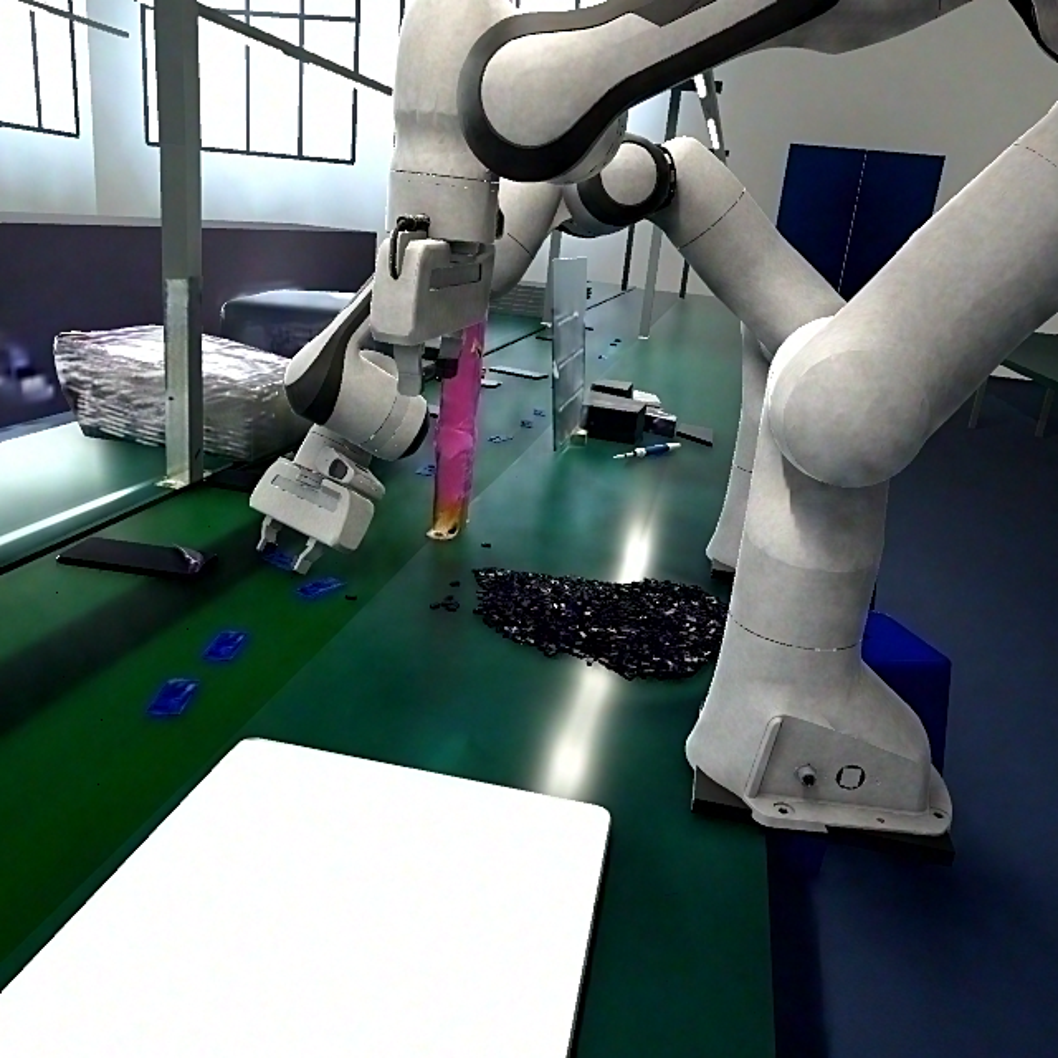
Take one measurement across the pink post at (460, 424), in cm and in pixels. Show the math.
Physical span ~ 5.6 cm
Opposite edges: (436, 421), (475, 426)
Span in pixels = sqrt((475 - 436)**2 + (426 - 421)**2) = 39 px
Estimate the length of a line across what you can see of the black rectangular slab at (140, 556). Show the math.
Physical span ~ 17.9 cm
Opposite edges: (71, 547), (210, 566)
Span in pixels = sqrt((210 - 71)**2 + (566 - 547)**2) = 140 px
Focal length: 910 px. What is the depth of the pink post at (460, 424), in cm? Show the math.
Depth = focal length * physical span / span in pixels = 910 * 5.6 / 39 = 130.7 cm
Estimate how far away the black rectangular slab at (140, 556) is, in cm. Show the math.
Depth = focal length * physical span / span in pixels = 910 * 17.9 / 140 = 116.3 cm
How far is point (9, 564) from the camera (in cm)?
108.1
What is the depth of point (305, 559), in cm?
114.8
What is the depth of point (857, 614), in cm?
72.0
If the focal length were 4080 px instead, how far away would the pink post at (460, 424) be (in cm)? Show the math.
Depth = focal length * physical span / span in pixels = 4080 * 5.6 / 39 = 585.8 cm
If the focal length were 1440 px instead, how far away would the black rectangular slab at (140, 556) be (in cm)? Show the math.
Depth = focal length * physical span / span in pixels = 1440 * 17.9 / 140 = 184.1 cm
